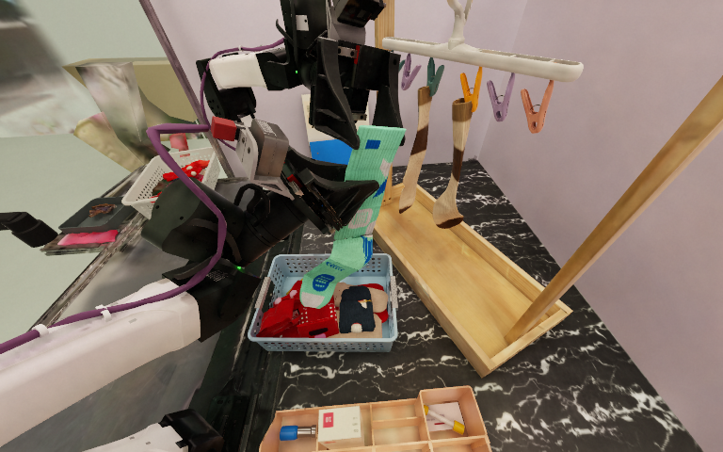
Along the camera's viewing axis, the white hanger is 15.1in out.
Between the wooden rack at (x=481, y=278) and the dark grey sock at (x=355, y=317), the greater distance from the camera belongs to the wooden rack.
The true width of the dark grey sock at (x=355, y=317) is 2.8in.
Of the blue plastic basket at (x=370, y=277) and the mint green socks at (x=377, y=154), the one nearer the lens is the mint green socks.
